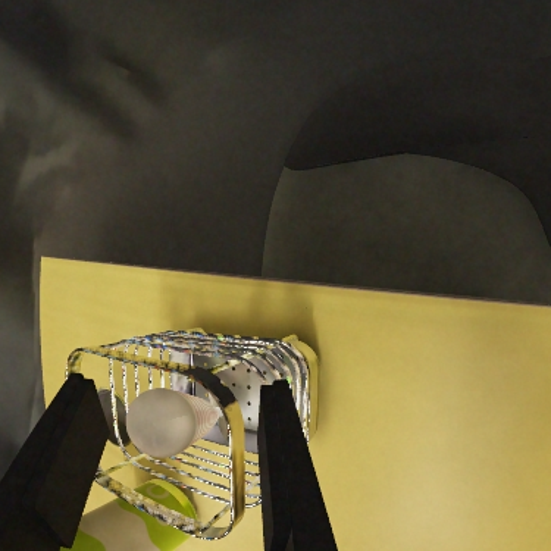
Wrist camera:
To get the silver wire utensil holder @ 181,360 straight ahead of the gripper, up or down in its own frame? Down.
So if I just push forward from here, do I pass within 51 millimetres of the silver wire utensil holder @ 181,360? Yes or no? No.
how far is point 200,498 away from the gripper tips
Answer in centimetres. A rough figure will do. 21 centimetres.
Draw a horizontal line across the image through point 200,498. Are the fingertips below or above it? Above.
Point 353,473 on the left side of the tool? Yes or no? No.
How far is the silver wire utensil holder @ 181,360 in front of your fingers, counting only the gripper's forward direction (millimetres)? 122 millimetres.
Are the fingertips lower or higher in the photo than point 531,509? Higher.
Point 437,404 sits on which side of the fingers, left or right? Right.
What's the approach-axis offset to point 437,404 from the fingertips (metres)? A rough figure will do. 0.05 metres.
